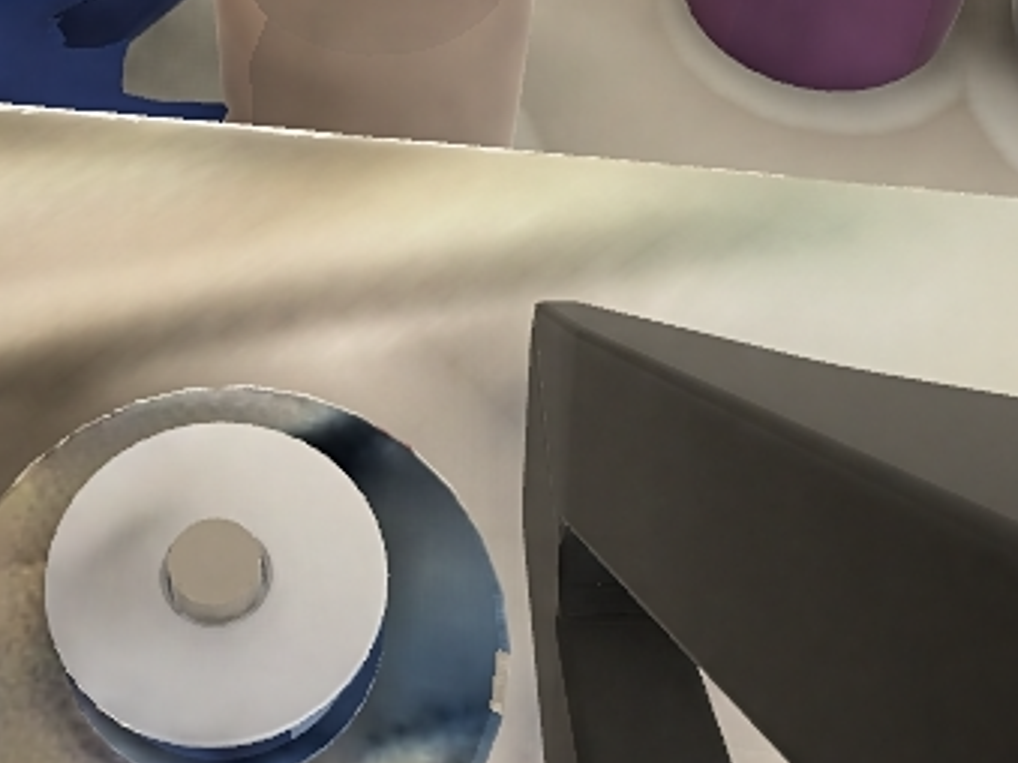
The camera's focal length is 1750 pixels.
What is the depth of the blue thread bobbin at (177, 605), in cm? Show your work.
True span ≈ 2.0 cm
Edges: (45, 605), (383, 605)
Apparent span = 383 − 45 = 338 px
Depth = focal length × true span ÷ apparent span = 1750 × 2.0 ÷ 338 = 10.4 cm
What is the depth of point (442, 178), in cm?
15.2
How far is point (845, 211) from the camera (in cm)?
15.4
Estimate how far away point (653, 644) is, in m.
0.084
